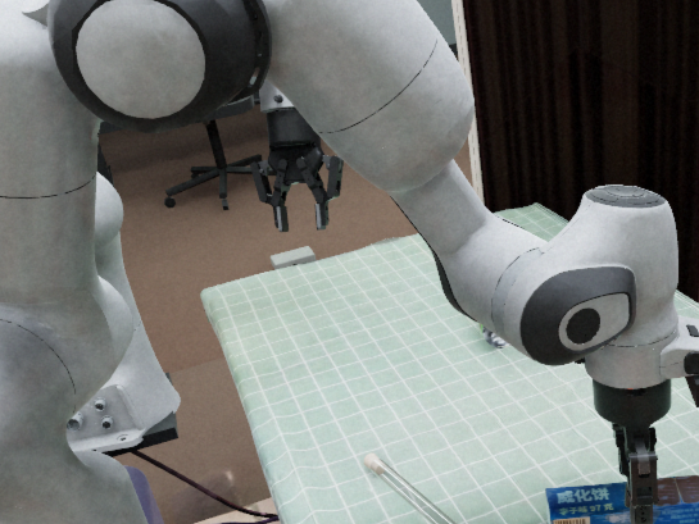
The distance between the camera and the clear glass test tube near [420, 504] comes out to 98.3 centimetres.
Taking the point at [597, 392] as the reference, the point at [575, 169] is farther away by 99.2 centimetres.
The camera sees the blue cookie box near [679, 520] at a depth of 86.2 centimetres.
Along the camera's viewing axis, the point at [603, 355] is 78.2 centimetres out.
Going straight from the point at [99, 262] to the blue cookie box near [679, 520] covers 76.5 centimetres.
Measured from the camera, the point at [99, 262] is 115.7 centimetres away.
